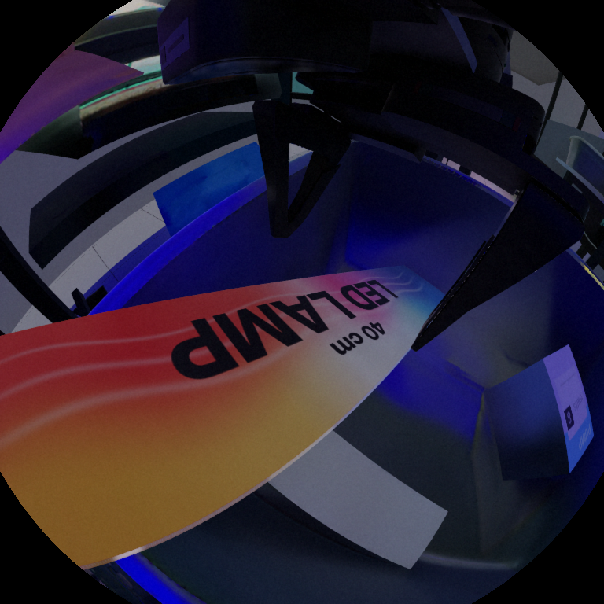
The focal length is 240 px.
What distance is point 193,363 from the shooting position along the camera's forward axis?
0.226 ft

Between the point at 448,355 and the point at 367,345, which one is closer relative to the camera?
the point at 367,345

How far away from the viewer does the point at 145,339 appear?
67 millimetres

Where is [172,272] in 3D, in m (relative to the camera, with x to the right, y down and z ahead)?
(-0.068, -0.015, 0.112)

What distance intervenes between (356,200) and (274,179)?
7.86 inches

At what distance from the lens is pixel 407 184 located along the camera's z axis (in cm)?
23.7

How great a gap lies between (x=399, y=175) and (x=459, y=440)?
0.32 m

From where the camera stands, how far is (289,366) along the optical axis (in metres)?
0.08

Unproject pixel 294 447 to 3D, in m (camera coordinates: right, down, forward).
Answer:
(-0.002, 0.041, 0.058)

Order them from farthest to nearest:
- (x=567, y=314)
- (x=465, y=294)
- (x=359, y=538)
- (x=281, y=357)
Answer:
(x=567, y=314)
(x=359, y=538)
(x=281, y=357)
(x=465, y=294)

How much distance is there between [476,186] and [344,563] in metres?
0.35

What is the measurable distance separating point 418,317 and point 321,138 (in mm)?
142

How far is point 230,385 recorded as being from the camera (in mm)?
68

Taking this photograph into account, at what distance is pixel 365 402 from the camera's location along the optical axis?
23.1 cm

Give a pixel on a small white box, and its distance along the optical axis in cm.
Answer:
(396, 513), 11.9 cm

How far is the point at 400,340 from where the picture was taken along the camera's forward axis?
0.13 m

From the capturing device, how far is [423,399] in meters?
0.23

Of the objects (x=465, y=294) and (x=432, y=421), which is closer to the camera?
(x=465, y=294)
